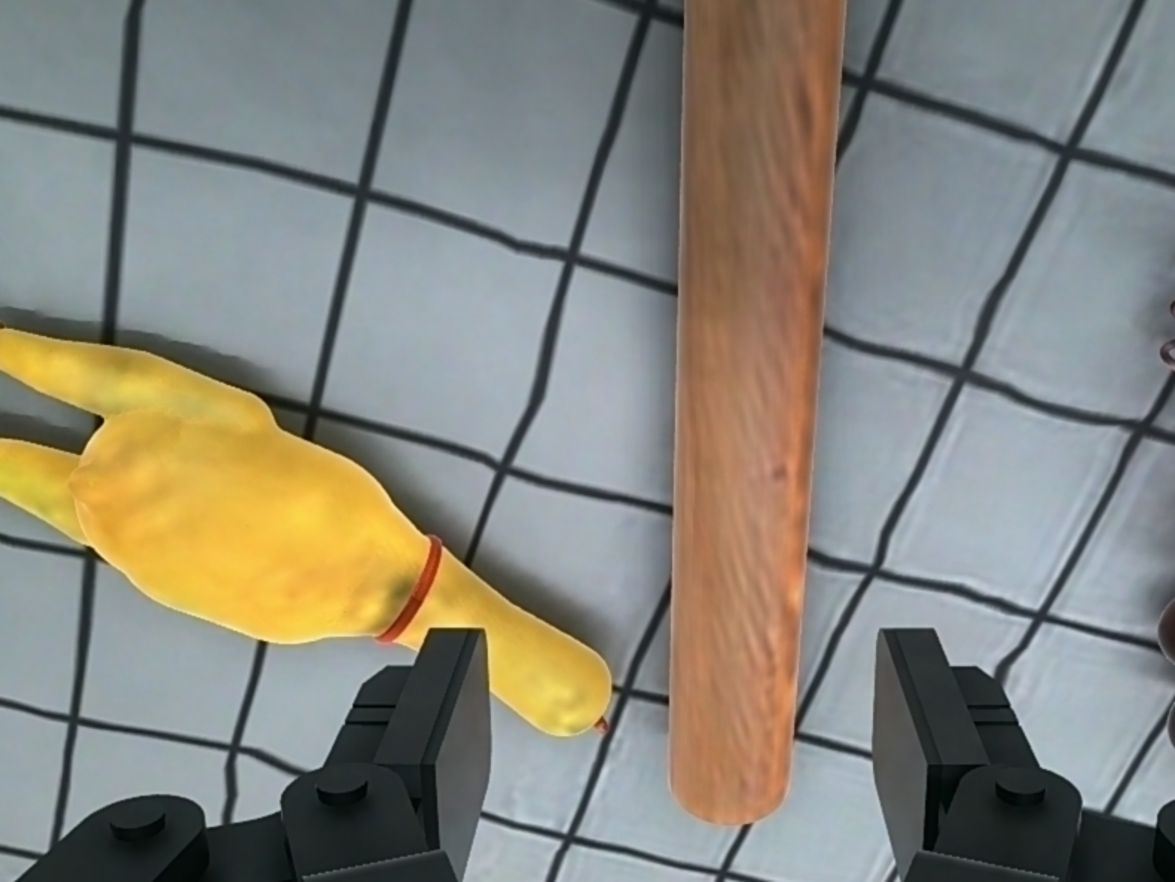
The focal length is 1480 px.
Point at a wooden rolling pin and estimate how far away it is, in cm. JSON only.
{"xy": [763, 432], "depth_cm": 25.6}
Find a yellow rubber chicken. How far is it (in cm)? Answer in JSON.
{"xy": [155, 460], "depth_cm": 26.2}
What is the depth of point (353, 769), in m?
0.148
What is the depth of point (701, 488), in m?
0.265
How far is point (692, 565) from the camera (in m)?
0.275
